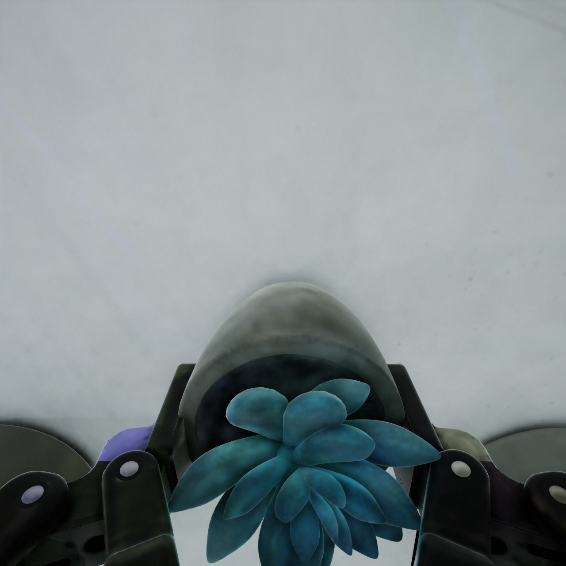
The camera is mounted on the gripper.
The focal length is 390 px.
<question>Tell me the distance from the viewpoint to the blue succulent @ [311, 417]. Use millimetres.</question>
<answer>83 millimetres</answer>
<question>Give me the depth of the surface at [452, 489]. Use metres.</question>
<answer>0.082 metres</answer>
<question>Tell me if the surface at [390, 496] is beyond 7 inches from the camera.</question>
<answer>No</answer>
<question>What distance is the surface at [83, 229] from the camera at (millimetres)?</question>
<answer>154 millimetres</answer>
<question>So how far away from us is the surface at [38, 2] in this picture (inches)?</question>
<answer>4.8 inches</answer>
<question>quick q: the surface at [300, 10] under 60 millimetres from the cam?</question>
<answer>No</answer>
